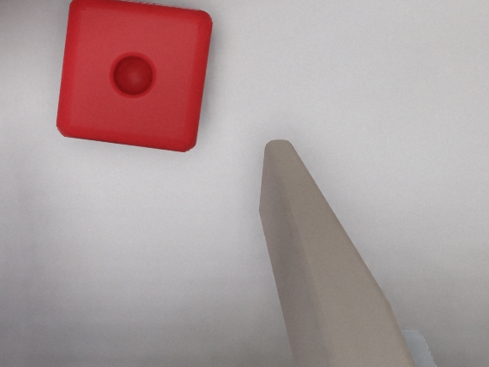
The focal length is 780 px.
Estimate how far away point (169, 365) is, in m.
0.222
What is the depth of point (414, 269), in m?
0.217
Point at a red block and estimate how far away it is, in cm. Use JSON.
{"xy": [147, 80], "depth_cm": 18.2}
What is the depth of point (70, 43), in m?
0.178
